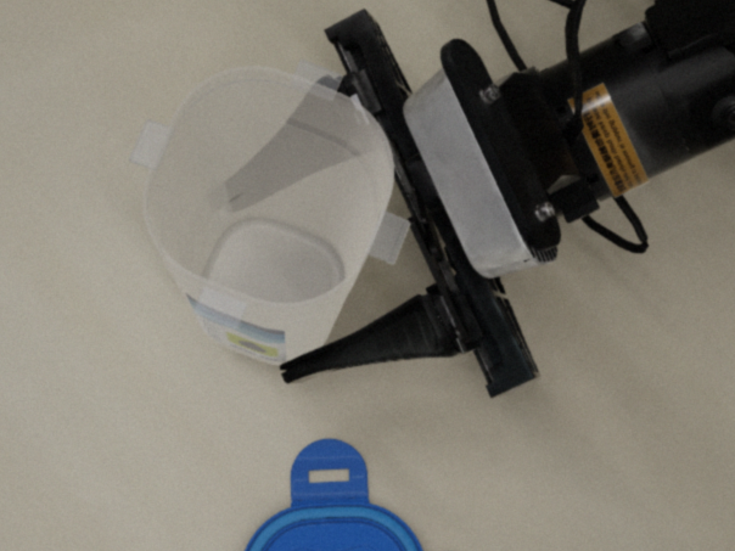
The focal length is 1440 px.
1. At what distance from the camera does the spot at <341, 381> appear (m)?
It's about 0.644 m away.
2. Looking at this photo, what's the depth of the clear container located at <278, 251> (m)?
Somewhere near 0.615 m.
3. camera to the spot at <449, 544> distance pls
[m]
I'd say 0.632 m.
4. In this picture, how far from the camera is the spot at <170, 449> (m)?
The camera is 0.633 m from the spot at <170, 449>.
